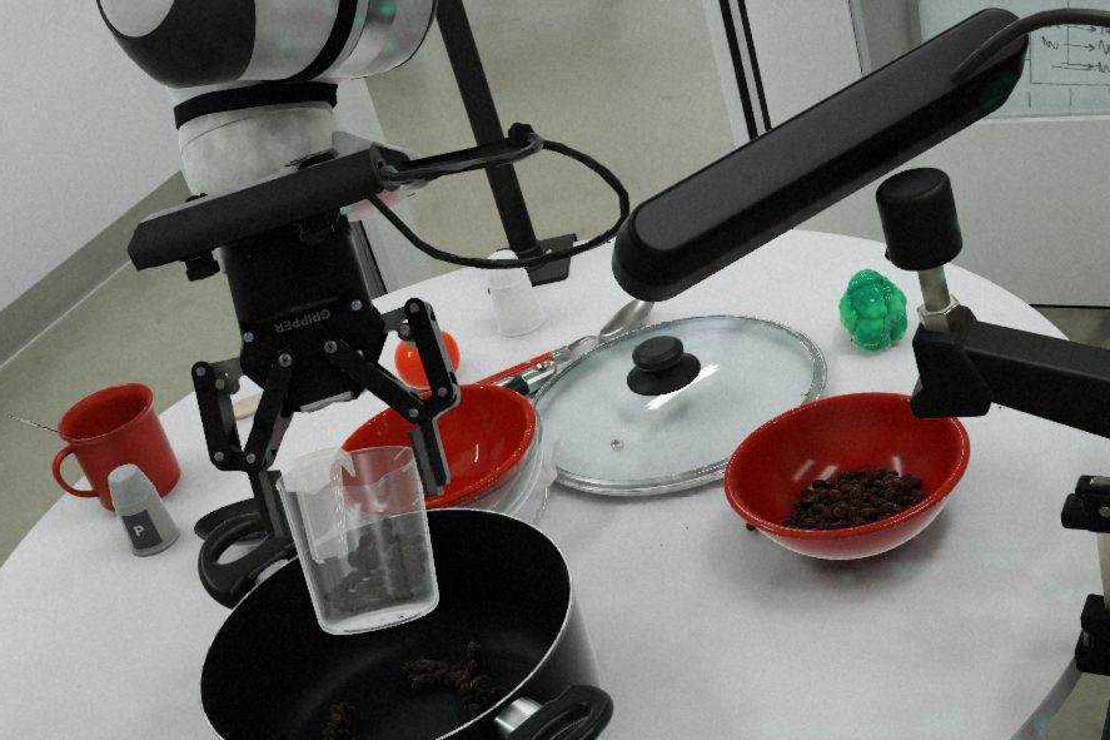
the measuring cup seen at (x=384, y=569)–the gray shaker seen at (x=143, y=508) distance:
0.55 meters
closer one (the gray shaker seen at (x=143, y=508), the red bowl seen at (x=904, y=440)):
The red bowl
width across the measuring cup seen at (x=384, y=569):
0.07 meters
